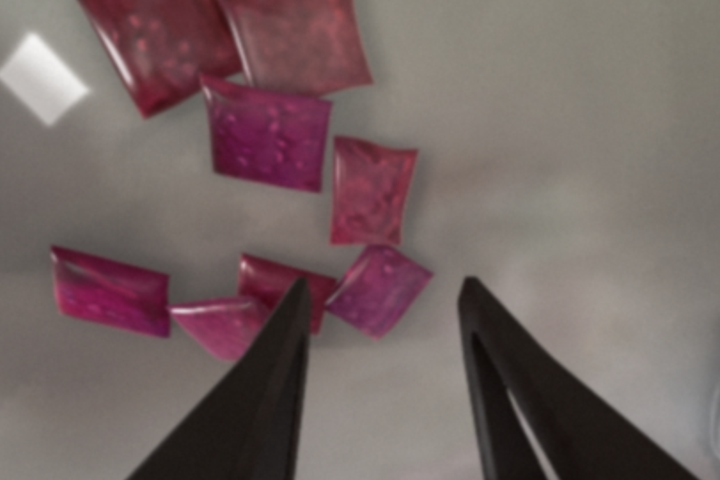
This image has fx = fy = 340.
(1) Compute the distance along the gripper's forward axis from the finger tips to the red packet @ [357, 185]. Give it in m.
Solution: About 0.048 meters along the axis.
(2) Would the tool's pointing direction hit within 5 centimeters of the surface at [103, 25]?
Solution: no
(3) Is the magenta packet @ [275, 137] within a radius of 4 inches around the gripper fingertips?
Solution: yes
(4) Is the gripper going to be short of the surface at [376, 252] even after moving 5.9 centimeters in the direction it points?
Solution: no
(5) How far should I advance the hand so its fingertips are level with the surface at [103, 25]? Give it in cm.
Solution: 6.8 centimeters ahead.
